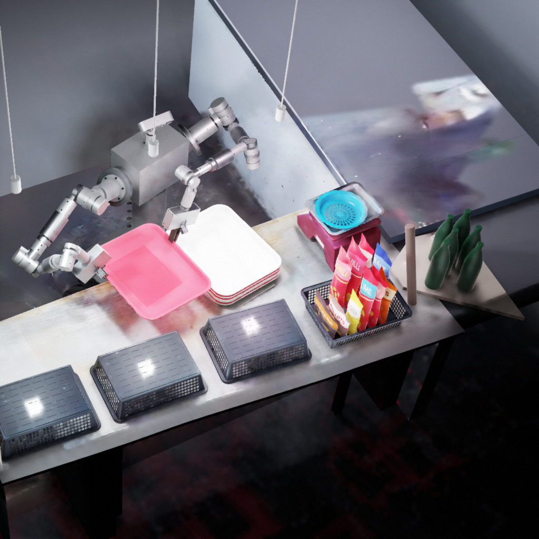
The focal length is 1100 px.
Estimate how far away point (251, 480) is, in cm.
496.0
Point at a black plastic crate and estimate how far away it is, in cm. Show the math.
Position in the image: (155, 357)
Edges: (100, 393), (193, 359)
Size in pixels = √((193 - 100)² + (393 - 359)²) = 99 px
Real size ≈ 38.1 cm
Depth = focal length × real size / size in pixels = 1100 × 38.1 / 99 = 423.3 cm
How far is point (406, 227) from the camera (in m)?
4.507
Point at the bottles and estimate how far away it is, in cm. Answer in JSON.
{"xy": [443, 249], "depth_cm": 456.2}
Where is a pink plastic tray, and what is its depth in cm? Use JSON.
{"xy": [141, 281], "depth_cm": 446.5}
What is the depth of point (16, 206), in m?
5.888
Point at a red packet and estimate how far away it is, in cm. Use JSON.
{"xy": [340, 273], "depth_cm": 443.6}
